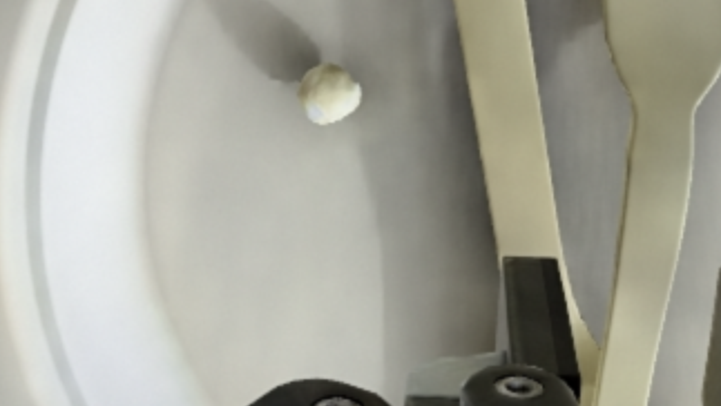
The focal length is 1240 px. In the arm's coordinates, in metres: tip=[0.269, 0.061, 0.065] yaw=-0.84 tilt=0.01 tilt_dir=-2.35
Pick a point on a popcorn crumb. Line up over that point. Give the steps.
Popcorn crumb: pixel (327, 103)
Where the gripper would land: (585, 192)
Offset right in the picture ~ -0.047 m
Offset up in the picture ~ 0.017 m
Picture right, in the arm's axes = (cos(yaw), sin(yaw)) = (cos(-0.84), sin(-0.84)) = (0.667, -0.745)
Picture up, in the arm's axes = (-sin(yaw), cos(yaw)) = (0.745, 0.667)
Move = offset right * picture right + offset up * picture up = -0.047 * (0.667, -0.745) + 0.017 * (0.745, 0.667) = (-0.019, 0.046) m
Goal = tip + move = (0.269, 0.061) + (-0.019, 0.046) = (0.250, 0.107) m
Length of the move = sqrt((-0.019)**2 + 0.046**2) = 0.050 m
Lined up before the move (within 0.02 m)? 0.050 >= 0.02, so no
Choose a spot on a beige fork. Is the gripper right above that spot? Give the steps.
Beige fork: pixel (666, 56)
Where the gripper would land: (585, 192)
Offset right in the picture ~ 0.009 m
Offset up in the picture ~ 0.027 m
Picture right, in the arm's axes = (cos(yaw), sin(yaw)) = (cos(-0.84), sin(-0.84)) = (0.667, -0.745)
Picture up, in the arm's axes = (-sin(yaw), cos(yaw)) = (0.745, 0.667)
Move = offset right * picture right + offset up * picture up = 0.009 * (0.667, -0.745) + 0.027 * (0.745, 0.667) = (0.026, 0.011) m
Goal = tip + move = (0.269, 0.061) + (0.026, 0.011) = (0.295, 0.072) m
Length of the move = sqrt(0.026**2 + 0.011**2) = 0.028 m
Lined up (within 0.02 m)? 0.028 >= 0.02, so no
